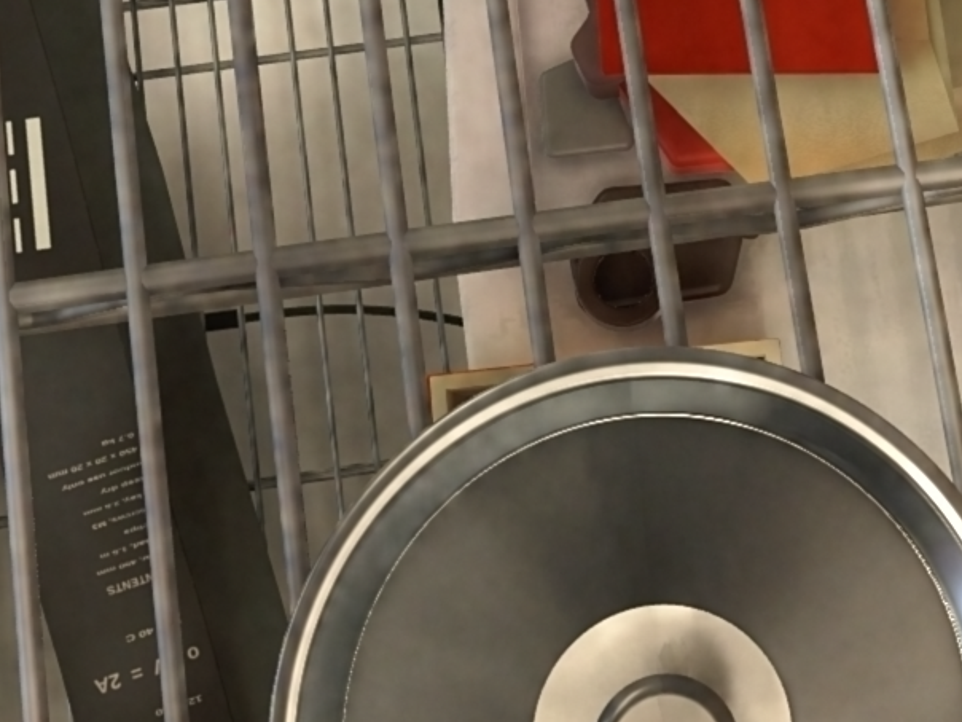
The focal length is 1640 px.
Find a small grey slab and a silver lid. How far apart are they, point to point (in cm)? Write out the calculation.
Small grey slab: pixel (598, 121), depth ≈ 68.7 cm
Silver lid: pixel (723, 721), depth ≈ 20.0 cm
Offset across the image ≈ 11.1 cm
Depth offset = 68.7 − 20.0 = 48.7 cm
Distance = √(offset across the image² + depth offset²) = √(11.1² + 48.7²) = 49.9 cm
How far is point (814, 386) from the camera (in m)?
0.22
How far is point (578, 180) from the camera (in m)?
0.69
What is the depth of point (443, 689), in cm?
21.0
